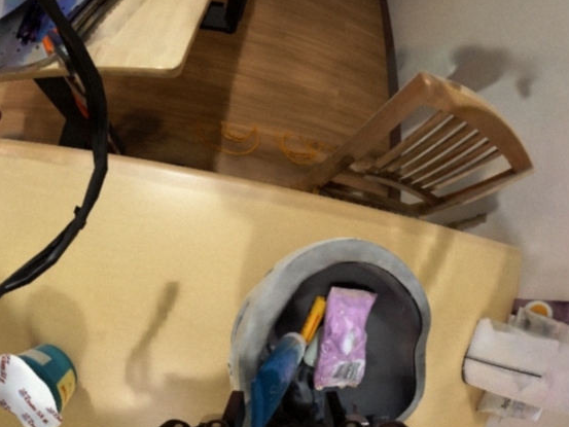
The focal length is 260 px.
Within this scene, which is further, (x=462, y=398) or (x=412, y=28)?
(x=412, y=28)

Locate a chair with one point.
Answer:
(397,109)

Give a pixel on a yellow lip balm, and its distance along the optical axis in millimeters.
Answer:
[313,320], 266 millimeters

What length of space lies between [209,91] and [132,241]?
3.464 feet

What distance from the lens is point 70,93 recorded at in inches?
16.08

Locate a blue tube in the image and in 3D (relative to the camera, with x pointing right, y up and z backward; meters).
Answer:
[261, 403], at (-0.015, -0.121, -0.136)

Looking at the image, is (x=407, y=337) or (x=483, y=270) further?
(x=483, y=270)

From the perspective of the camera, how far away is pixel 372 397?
259 millimetres

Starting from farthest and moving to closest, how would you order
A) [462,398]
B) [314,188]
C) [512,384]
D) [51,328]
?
[314,188] → [462,398] → [512,384] → [51,328]

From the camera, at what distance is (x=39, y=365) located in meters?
0.153

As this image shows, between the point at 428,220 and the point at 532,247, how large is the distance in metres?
0.510

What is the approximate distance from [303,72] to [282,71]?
119mm

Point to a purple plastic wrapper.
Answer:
(346, 336)

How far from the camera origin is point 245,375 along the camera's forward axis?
168 millimetres

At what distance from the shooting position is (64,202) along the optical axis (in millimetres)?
240

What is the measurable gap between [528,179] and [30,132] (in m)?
2.050

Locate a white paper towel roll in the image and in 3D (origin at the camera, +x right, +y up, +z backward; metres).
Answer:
(546, 353), at (0.471, -0.248, -0.250)

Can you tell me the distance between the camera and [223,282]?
0.959 feet

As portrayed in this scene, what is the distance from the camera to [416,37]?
4.024 ft

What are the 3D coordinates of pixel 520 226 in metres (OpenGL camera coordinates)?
(0.761, -0.039, -0.606)

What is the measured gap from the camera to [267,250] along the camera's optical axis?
0.314 metres

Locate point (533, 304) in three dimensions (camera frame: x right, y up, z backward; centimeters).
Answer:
(65.7, -23.5, -44.0)
